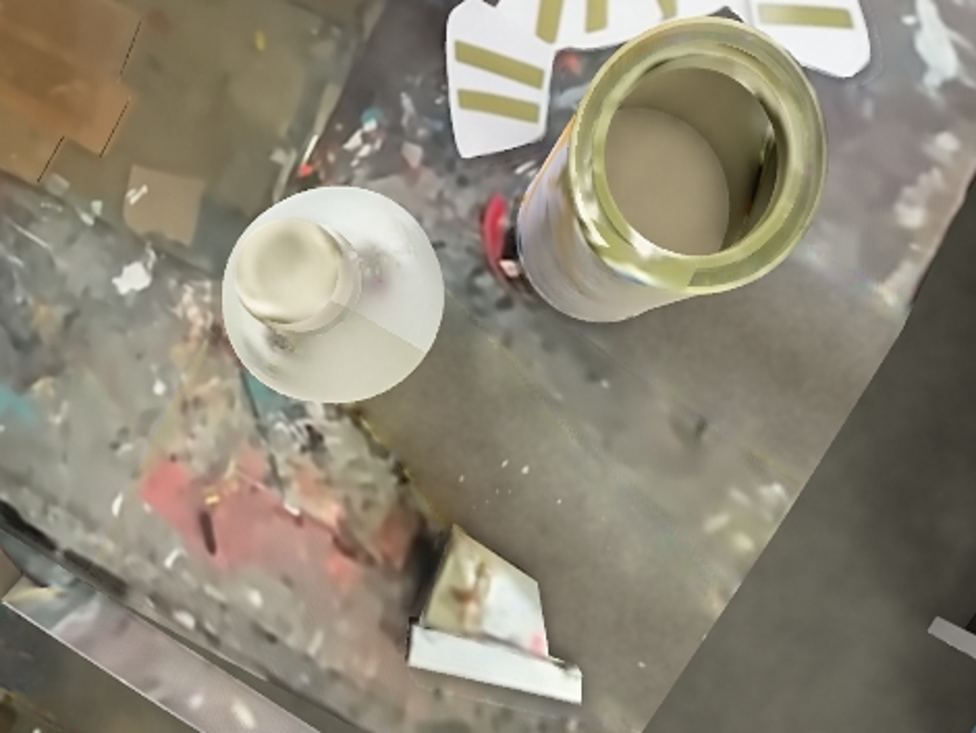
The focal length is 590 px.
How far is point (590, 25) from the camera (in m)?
0.385
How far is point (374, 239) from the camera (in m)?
0.196
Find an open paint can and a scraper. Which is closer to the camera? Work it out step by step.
Open paint can: at (675, 136), depth ~ 32.5 cm
Scraper: at (491, 636), depth ~ 37.8 cm
Compare the depths: 32.5 < 37.8
Closer: open paint can
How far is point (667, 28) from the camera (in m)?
0.253
